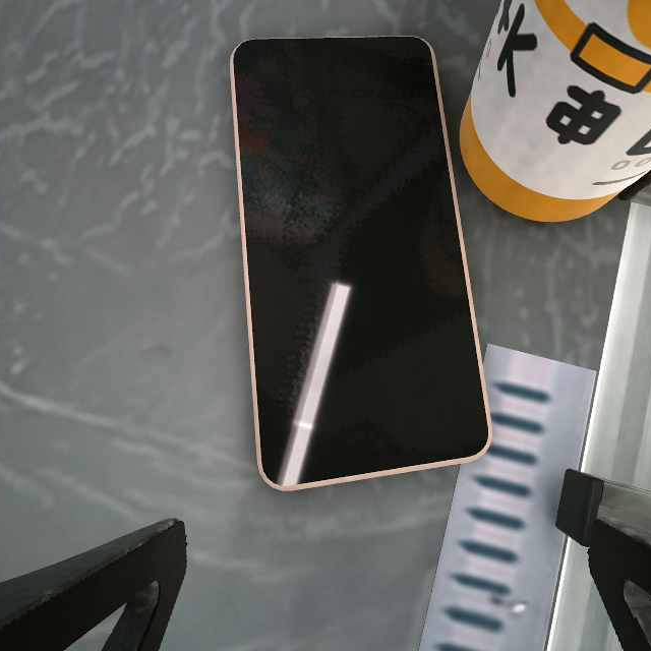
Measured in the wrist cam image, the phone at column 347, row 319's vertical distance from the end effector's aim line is 4.2 cm up.
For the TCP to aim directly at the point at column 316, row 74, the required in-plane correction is 2.3 cm left and 12.8 cm up.
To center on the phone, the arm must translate left.
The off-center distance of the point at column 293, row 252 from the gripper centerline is 3.0 cm left.
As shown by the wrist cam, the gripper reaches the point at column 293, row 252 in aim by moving up.
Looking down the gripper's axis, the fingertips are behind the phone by 6.0 cm.
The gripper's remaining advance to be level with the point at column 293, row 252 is 6.8 cm.
